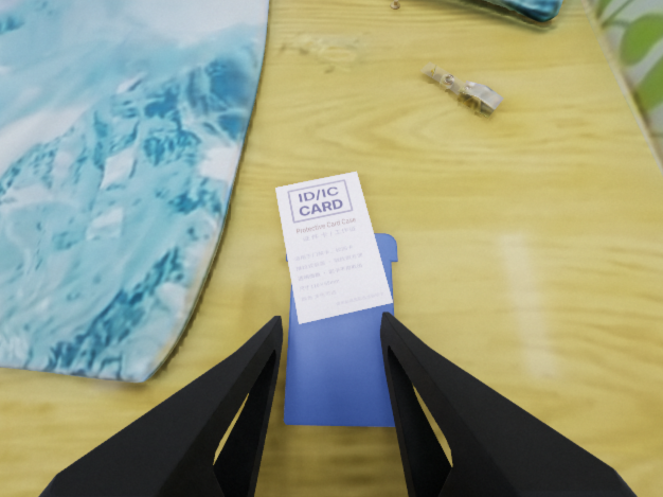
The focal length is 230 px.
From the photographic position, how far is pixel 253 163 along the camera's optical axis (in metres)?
0.162

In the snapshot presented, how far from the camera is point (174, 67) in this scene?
174mm

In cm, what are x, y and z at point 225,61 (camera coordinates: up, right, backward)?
(13.9, -7.9, -17.4)

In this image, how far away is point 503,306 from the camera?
134mm

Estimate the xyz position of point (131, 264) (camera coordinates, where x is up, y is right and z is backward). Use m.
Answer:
(-0.009, -0.113, -0.134)

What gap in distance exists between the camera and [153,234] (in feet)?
0.455

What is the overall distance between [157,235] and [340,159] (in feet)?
0.404

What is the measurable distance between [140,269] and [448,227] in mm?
184

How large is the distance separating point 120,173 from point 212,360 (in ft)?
0.434

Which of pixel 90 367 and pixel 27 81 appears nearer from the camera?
pixel 90 367

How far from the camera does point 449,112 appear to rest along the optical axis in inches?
6.60

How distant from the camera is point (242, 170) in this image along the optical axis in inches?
6.32

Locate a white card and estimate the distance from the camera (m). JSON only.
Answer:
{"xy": [308, 210], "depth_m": 0.146}

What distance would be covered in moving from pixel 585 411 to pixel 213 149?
10.34 inches

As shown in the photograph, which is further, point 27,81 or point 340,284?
point 27,81

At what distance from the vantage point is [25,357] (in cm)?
12.5

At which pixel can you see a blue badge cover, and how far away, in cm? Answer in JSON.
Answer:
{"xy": [342, 351], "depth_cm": 12.7}

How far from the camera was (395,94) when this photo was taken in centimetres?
17.3

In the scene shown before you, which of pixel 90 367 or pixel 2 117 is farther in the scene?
pixel 2 117
